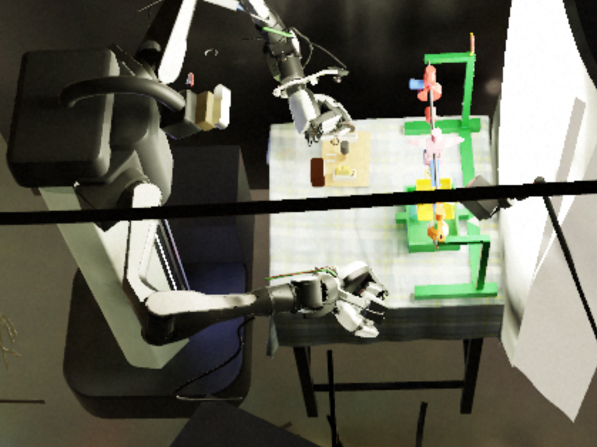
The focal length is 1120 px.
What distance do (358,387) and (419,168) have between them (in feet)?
2.247

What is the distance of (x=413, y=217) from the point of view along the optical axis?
2.549 meters

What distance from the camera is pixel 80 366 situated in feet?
10.057

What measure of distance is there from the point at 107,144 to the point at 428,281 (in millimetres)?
780

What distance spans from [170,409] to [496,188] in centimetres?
201.5

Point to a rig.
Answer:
(470, 127)

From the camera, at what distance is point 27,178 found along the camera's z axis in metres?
2.199

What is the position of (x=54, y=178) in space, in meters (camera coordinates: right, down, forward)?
(-0.476, -0.088, 2.197)

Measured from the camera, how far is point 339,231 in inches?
101.44

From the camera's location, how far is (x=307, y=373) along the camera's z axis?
2890 mm

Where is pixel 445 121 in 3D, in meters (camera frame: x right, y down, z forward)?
(0.348, -0.242, 2.671)

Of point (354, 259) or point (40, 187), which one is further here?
point (354, 259)

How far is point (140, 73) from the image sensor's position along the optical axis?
2328 millimetres

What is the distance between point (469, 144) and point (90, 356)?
47.21 inches

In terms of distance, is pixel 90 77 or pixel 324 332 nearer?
pixel 90 77

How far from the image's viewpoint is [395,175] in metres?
2.637

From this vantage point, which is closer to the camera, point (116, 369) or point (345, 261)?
point (345, 261)

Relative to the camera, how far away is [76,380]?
3.046 m
